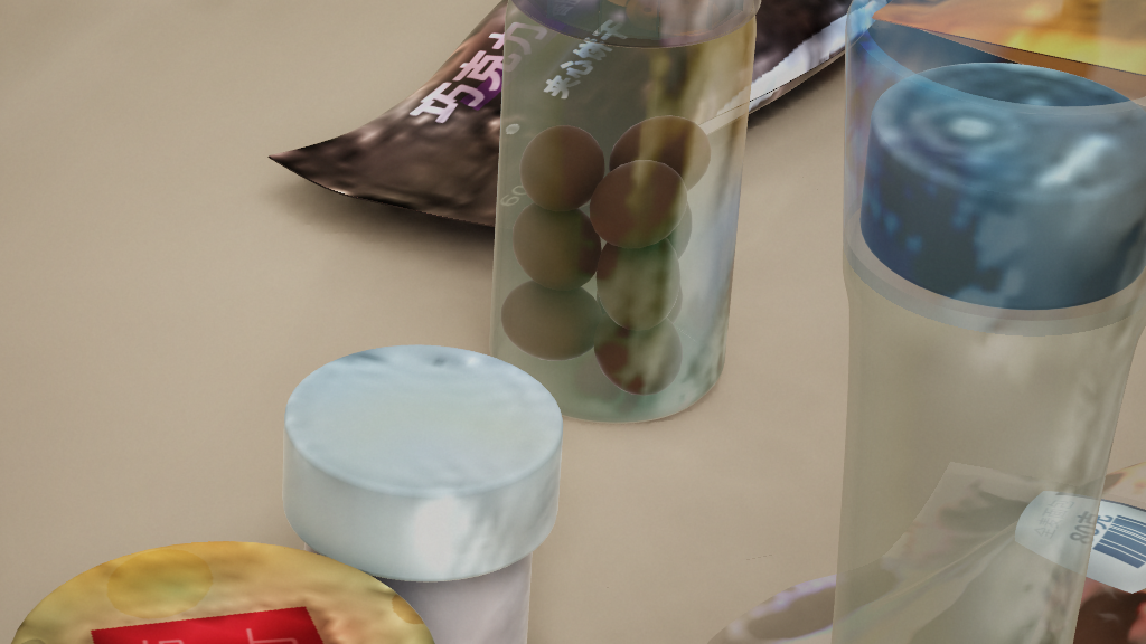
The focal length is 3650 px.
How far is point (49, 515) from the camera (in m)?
0.74
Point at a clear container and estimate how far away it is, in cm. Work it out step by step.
Pixel: (988, 433)
Endpoints: (845, 444), (1110, 452)
Span in pixels = √((1110 − 845)² + (452 − 444)²) = 265 px
Actual span ≈ 4.4 cm
Distance = focal length × actual span / span in pixels = 3650 × 4.4 / 265 = 60.6 cm
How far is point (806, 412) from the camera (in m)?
0.79
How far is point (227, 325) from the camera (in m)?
0.81
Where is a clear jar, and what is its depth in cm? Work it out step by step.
Pixel: (617, 246)
Endpoints: (496, 207), (737, 223)
Span in pixels = √((737 − 496)² + (223 − 207)²) = 242 px
Actual span ≈ 5.1 cm
Distance = focal length × actual span / span in pixels = 3650 × 5.1 / 242 = 76.9 cm
